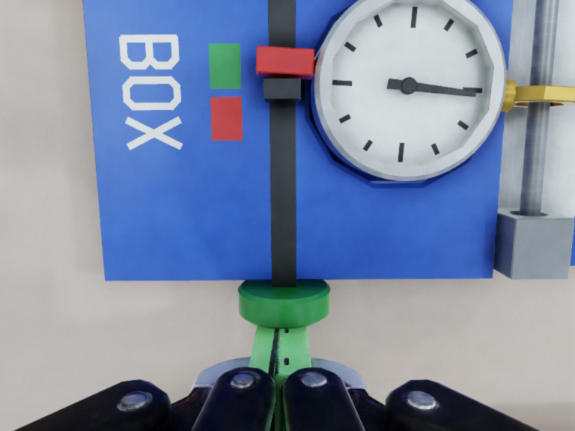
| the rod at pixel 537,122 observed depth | 0.11 m |
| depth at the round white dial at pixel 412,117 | 0.10 m |
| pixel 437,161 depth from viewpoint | 0.10 m |
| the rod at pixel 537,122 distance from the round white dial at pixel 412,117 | 0.03 m |
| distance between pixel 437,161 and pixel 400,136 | 0.01 m |
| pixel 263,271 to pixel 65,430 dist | 0.06 m |
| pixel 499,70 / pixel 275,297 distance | 0.08 m |
